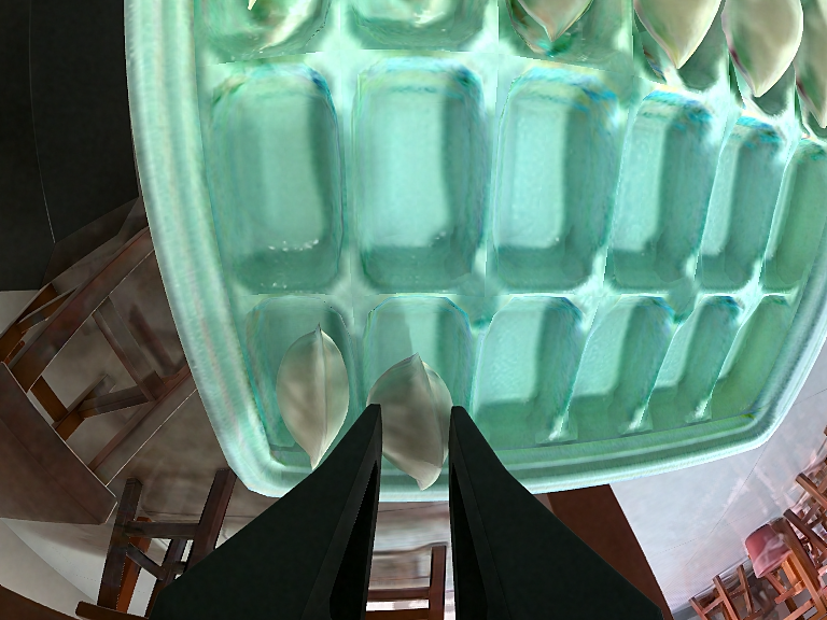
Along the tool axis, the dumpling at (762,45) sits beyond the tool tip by 2.1 cm.
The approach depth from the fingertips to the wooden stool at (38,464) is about 7.0 cm.
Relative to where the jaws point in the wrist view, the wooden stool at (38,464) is 19.6 cm down.
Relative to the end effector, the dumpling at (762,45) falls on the right.
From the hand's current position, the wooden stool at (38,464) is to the left.
